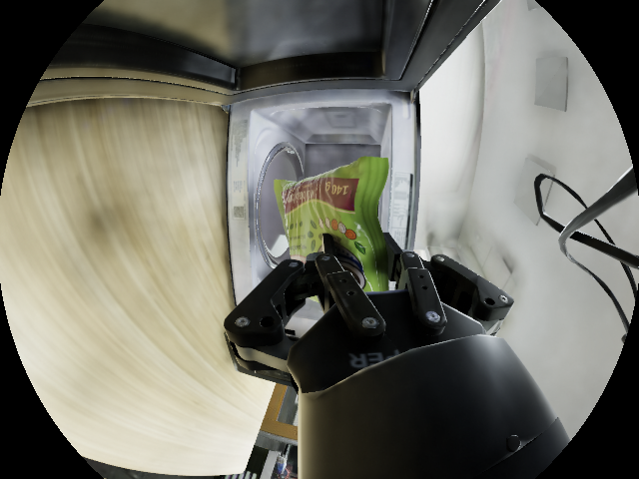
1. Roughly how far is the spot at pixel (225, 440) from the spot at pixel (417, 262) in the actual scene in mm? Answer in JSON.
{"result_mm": 465}
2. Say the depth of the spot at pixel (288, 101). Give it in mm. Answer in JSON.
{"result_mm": 232}
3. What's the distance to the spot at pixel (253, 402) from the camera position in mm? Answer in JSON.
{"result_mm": 398}
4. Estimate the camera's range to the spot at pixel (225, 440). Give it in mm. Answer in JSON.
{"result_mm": 272}
